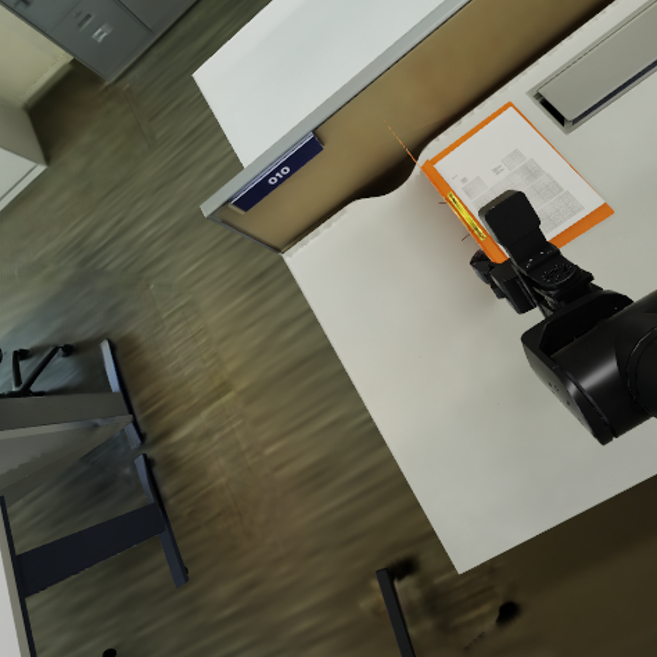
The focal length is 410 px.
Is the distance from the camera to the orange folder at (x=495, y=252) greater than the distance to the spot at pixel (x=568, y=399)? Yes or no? Yes.
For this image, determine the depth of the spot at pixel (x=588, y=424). It's 11.9 inches away.
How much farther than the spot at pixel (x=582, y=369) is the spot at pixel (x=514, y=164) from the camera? The spot at pixel (x=514, y=164) sits 20.7 inches further back.
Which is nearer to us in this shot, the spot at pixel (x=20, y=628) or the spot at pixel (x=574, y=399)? The spot at pixel (x=574, y=399), it seems.
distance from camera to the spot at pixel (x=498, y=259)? 32.9 inches, roughly.
